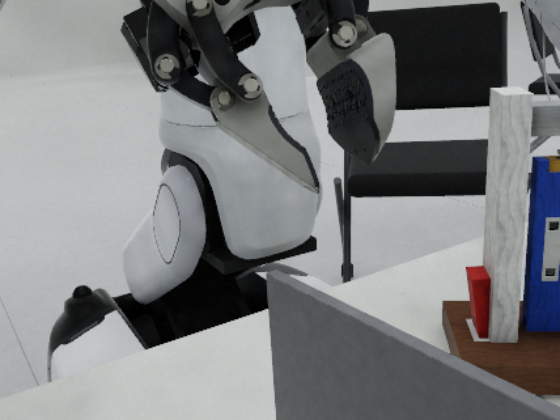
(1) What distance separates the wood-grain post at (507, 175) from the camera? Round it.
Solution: About 0.46 m.
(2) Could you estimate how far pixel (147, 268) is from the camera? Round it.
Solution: About 1.12 m.
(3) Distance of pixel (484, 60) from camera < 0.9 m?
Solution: No.
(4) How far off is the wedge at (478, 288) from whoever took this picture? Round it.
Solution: About 0.49 m.
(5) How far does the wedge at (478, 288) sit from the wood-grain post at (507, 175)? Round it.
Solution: About 0.09 m.
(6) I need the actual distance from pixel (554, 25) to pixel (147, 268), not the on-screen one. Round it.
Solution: About 0.77 m.
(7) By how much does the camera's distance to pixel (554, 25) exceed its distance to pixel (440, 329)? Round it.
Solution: About 0.34 m.
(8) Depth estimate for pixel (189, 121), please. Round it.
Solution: About 0.84 m.
